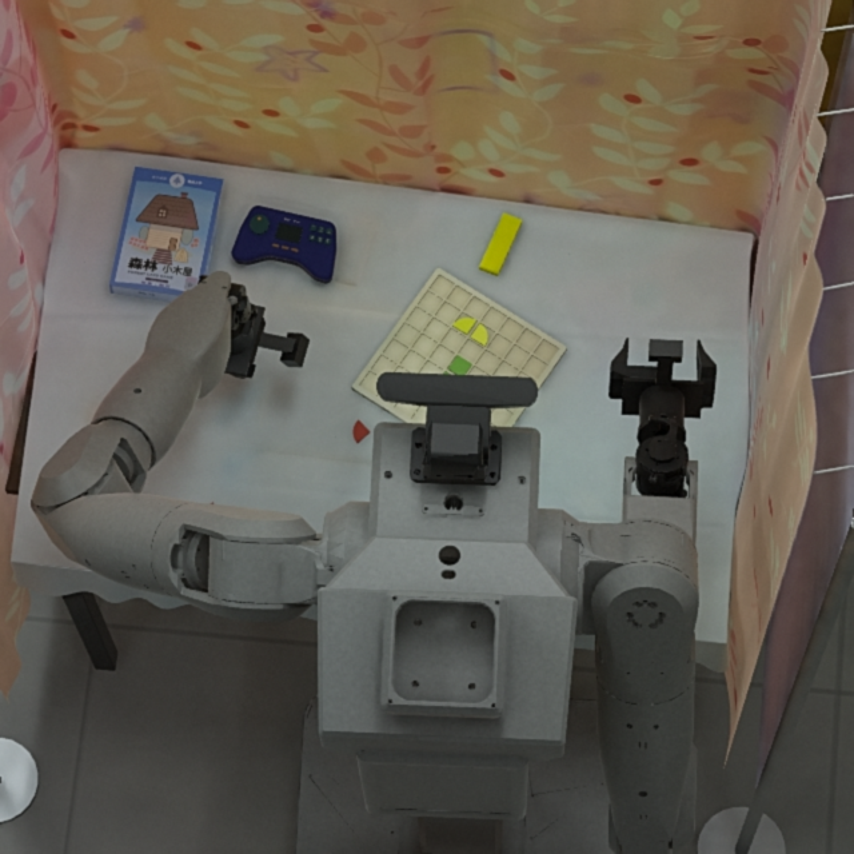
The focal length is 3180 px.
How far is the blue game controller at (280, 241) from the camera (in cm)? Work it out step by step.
True size ≈ 14.3 cm
Edges: (239, 232), (336, 254)
Apparent size = √((336 − 239)² + (254 − 232)²) = 99 px
Distance = focal length × true size ÷ apparent size = 3180 × 14.3 ÷ 99 = 459.3 cm
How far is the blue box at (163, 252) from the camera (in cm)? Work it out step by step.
True size ≈ 19.2 cm
Edges: (154, 300), (180, 173)
Apparent size = √((180 − 154)² + (300 − 173)²) = 130 px
Distance = focal length × true size ÷ apparent size = 3180 × 19.2 ÷ 130 = 469.7 cm
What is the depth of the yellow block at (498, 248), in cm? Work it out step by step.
True size ≈ 9.5 cm
Edges: (487, 273), (513, 216)
Apparent size = √((513 − 487)² + (273 − 216)²) = 63 px
Distance = focal length × true size ÷ apparent size = 3180 × 9.5 ÷ 63 = 479.5 cm
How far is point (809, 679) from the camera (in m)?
3.962
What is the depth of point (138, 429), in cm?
400.6
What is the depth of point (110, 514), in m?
3.751
